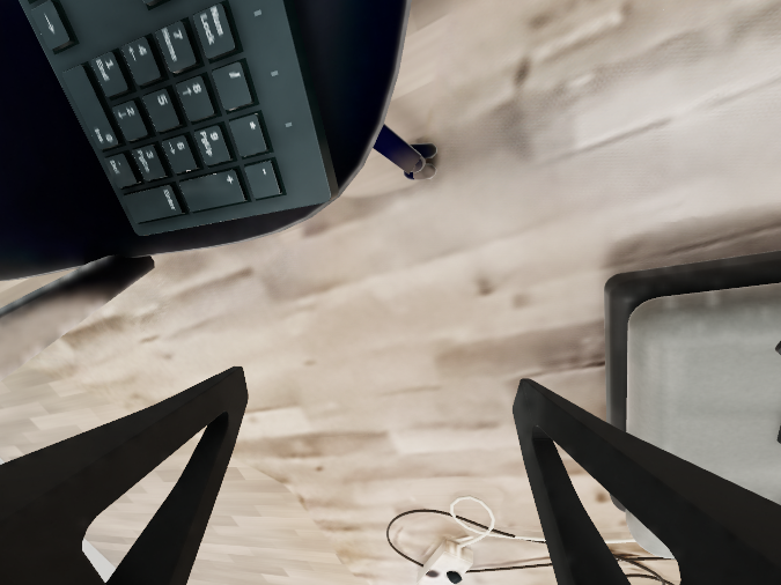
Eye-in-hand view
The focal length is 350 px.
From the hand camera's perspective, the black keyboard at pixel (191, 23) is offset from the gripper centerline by 11.2 cm up.
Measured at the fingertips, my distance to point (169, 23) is 17.1 cm.
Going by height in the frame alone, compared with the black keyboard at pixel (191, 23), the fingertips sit lower.
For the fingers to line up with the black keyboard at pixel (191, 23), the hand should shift 8.0 cm to the left.
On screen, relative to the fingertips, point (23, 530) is lower.
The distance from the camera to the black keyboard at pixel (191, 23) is 14.2 cm.
